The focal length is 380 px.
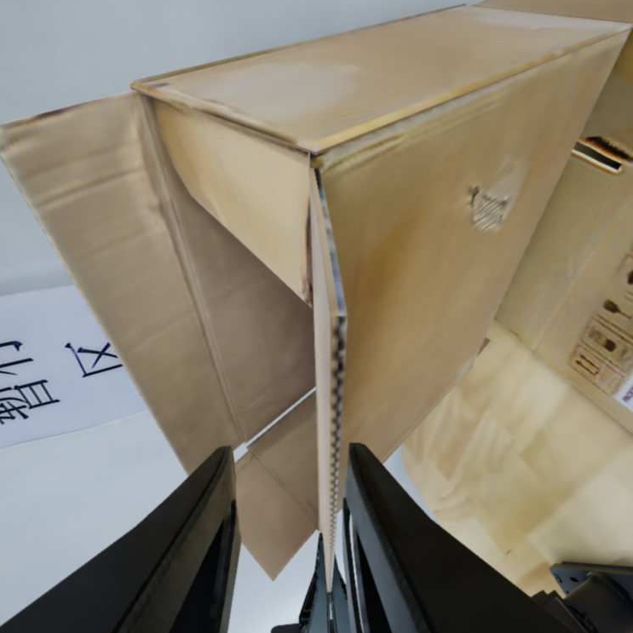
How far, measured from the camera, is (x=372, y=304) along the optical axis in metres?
0.18

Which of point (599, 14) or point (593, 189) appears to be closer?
point (599, 14)

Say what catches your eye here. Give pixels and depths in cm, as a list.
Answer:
- brown cardboard box (356, 226): 14.2 cm

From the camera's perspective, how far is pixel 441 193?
0.581 ft

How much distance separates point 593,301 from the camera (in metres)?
0.39

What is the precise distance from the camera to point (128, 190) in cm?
19.2

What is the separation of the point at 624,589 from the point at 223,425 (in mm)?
519

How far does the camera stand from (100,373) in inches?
16.84

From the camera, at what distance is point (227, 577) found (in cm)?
7.7

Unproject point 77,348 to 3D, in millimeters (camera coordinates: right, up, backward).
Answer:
(-244, -33, -392)

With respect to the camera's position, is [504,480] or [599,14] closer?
[599,14]

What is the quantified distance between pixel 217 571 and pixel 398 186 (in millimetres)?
134

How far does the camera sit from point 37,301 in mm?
330

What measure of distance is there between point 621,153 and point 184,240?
35.8 cm

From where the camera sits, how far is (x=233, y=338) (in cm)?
31.5

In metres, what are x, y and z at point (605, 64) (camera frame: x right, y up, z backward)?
(0.187, 0.163, -0.245)

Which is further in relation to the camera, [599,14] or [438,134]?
[599,14]

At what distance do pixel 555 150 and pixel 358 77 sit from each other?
18.6 centimetres
